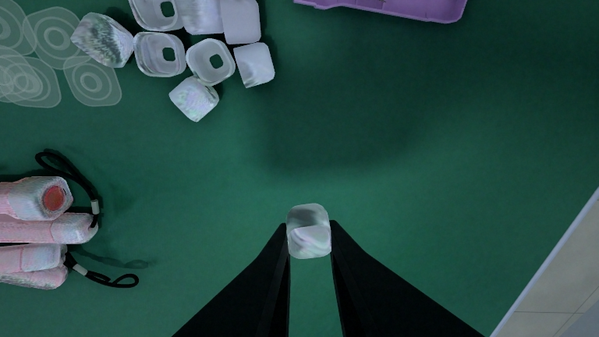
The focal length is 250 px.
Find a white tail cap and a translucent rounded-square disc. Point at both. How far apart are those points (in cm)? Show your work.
White tail cap: pixel (207, 76), depth ≈ 13.9 cm
Translucent rounded-square disc: pixel (47, 76), depth ≈ 13.5 cm
Gap across the image ≈ 8.4 cm
Depth gap = 13.9 - 13.5 = 0.4 cm
Straight-line distance = √(gap across the image² + depth gap²) = √(8.4² + 0.4²) = 8.4 cm
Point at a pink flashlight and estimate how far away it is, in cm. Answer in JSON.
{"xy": [40, 255], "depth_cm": 16.7}
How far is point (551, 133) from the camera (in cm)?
17.6
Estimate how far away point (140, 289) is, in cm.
21.1
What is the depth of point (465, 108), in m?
0.16
